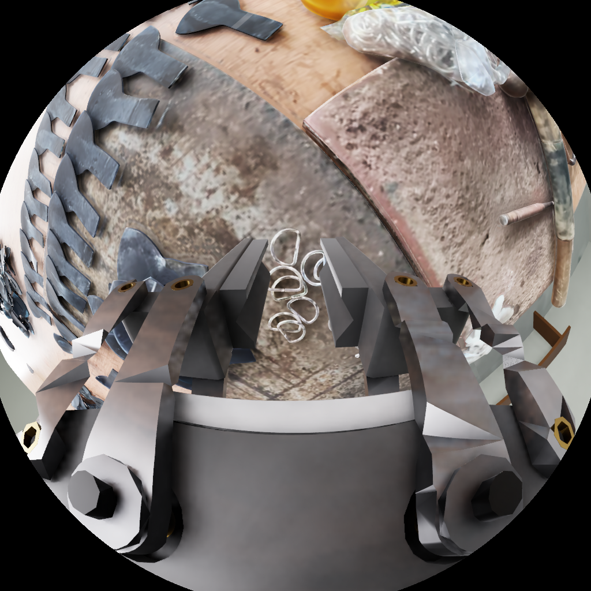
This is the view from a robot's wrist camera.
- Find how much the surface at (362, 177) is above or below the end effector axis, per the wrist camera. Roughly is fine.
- Viewed through the wrist-mounted camera, the surface at (362, 177) is displaced vertically from the gripper's boresight by 4 cm up.
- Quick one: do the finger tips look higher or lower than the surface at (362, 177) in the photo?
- The finger tips are lower in the photo.
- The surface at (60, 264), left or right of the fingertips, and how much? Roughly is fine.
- With respect to the gripper tips, the lateral displacement of the surface at (60, 264) is 23 cm left.
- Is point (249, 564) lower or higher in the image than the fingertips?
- Point (249, 564) is lower in the image.
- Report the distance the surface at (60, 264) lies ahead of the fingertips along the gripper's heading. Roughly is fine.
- In the pointing direction, the distance still to close between the jaws and the surface at (60, 264) is 2 cm.
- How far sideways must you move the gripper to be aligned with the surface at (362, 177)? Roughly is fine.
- The left/right displacement of the surface at (362, 177) relative to the tool tip is 4 cm right.
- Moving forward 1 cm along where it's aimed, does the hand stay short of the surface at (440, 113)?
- Yes
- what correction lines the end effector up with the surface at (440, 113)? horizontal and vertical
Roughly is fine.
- To face the surface at (440, 113) head-on, the hand should translate 9 cm right and 10 cm up.
